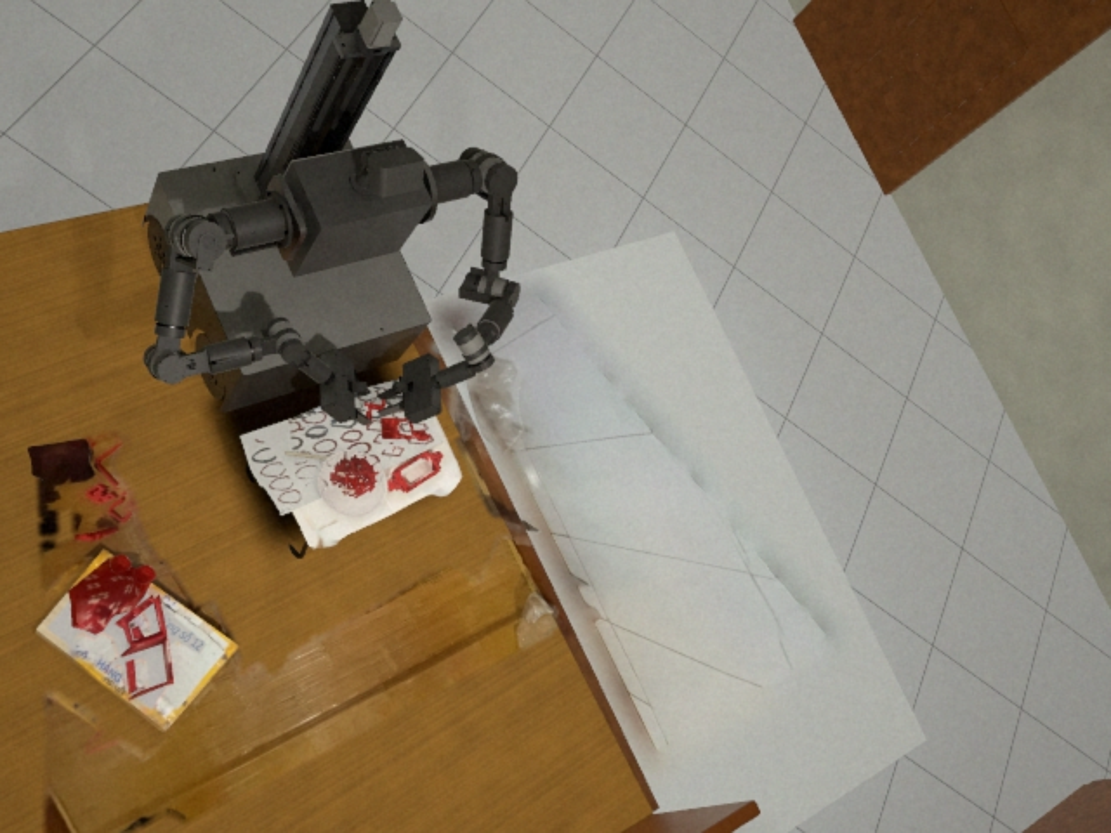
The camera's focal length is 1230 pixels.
### how wide would u say the white round tray is
No need to be exact.
0.2 m.

### how far the white rectangular box at pixel (188, 649) from the white round tray at pixel (367, 502)
No need to be exact.
0.6 m.

### Please report the distance between the lens and the instruction sheets. No need to be exact.
3.1 m.

### Report the depth value at the clear plastic bag at pixel (499, 426). No need to be exact.
4.0 m.

